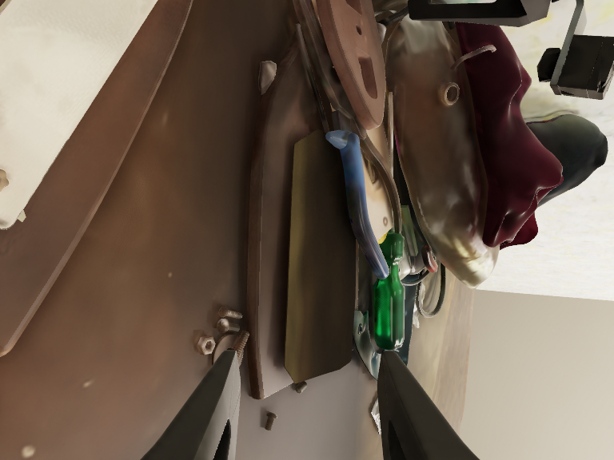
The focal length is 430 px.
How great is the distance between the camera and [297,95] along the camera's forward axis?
0.267 metres

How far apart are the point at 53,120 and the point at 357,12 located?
0.750 ft

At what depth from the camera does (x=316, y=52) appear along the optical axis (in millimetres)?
267

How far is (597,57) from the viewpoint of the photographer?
0.206 meters

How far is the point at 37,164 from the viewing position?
0.140 metres

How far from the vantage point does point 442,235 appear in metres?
0.371

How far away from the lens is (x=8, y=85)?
13.3 centimetres

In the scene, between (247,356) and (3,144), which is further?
(247,356)

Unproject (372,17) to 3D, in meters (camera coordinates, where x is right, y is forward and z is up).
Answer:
(0.048, 0.315, 0.155)

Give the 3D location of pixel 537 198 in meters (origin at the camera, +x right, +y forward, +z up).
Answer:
(0.212, 0.396, 0.029)

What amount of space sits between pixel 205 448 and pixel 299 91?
9.11 inches

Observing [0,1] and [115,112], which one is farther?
[115,112]

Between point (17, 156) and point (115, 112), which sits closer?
point (17, 156)

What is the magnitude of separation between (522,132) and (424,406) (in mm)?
354

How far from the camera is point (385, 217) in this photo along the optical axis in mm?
335

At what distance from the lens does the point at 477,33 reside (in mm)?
357
